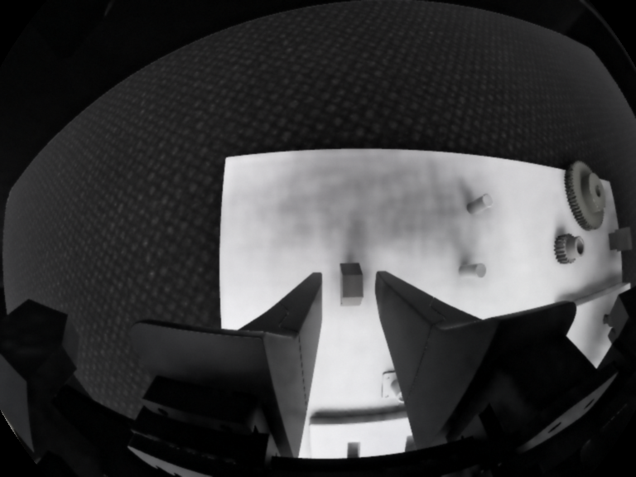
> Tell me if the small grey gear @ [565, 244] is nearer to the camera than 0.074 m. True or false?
false
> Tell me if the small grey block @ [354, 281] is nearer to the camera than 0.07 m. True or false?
false
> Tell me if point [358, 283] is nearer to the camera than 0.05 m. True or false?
false
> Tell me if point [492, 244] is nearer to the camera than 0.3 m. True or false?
true
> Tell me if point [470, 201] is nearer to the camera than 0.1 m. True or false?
false
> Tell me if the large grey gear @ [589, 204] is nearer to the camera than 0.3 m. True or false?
true
